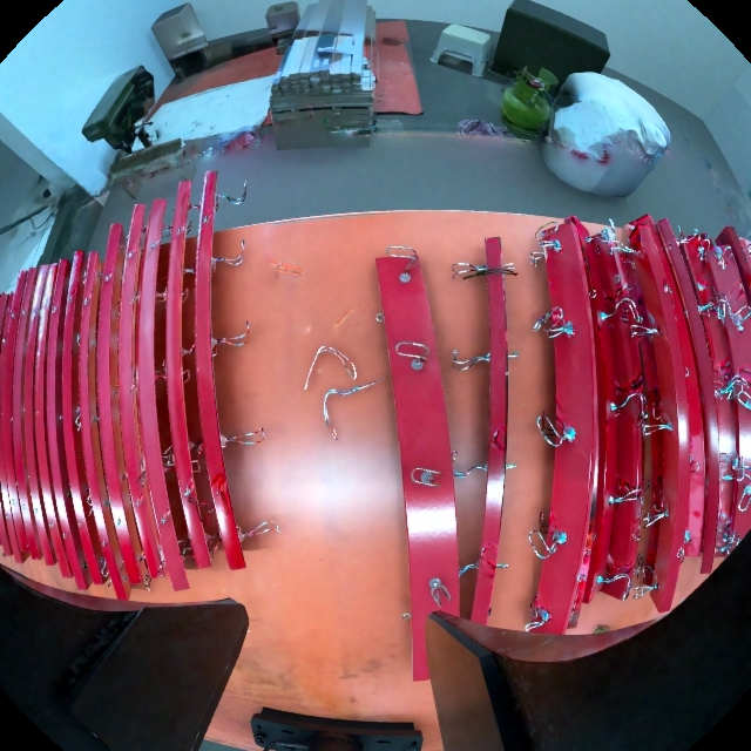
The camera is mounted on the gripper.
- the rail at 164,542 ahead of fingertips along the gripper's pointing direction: 132 mm
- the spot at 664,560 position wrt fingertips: 311 mm to the right, 138 mm down and 111 mm forward
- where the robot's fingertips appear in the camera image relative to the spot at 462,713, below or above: above
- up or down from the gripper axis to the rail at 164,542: down
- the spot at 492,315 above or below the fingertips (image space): above
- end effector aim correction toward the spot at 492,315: 112 mm to the right and 91 mm up
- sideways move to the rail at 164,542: 171 mm to the left
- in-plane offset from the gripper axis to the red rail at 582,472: 189 mm to the right and 35 mm down
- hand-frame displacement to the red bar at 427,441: 57 mm to the right, 12 mm down and 183 mm forward
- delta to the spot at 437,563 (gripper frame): 65 mm to the right, 108 mm down and 144 mm forward
